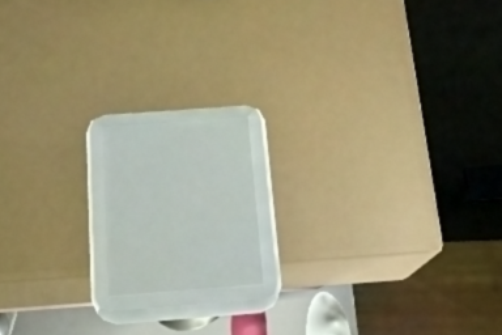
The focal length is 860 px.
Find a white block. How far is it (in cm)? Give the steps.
Position in the image: (150, 213)
Edge pixels: (173, 110), (188, 319)
Size in the image = √((188 − 173)² + (319 − 110)²) = 210 px
Actual size ≈ 4.5 cm
Distance = focal length × actual size / size in the image = 860 × 4.5 / 210 = 18.4 cm
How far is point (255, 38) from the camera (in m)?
0.217
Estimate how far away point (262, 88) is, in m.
0.213
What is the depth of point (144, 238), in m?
0.180
